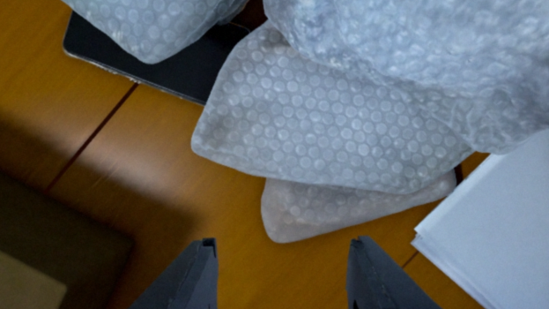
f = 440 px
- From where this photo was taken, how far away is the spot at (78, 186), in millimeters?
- 417 mm
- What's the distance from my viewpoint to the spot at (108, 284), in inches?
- 15.4 in
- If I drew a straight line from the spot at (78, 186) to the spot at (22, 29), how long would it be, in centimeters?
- 15.7 cm
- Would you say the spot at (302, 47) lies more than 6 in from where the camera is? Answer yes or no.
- Yes
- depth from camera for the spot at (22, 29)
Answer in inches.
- 16.2 in
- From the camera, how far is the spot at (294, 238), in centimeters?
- 38.9 cm
